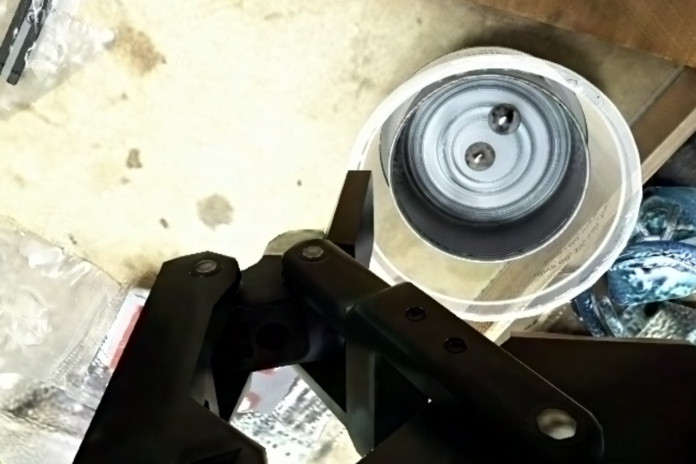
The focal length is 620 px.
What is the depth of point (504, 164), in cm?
29.5
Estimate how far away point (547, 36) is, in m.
0.279
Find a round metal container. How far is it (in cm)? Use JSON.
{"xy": [442, 215], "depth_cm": 31.0}
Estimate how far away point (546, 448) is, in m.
0.072
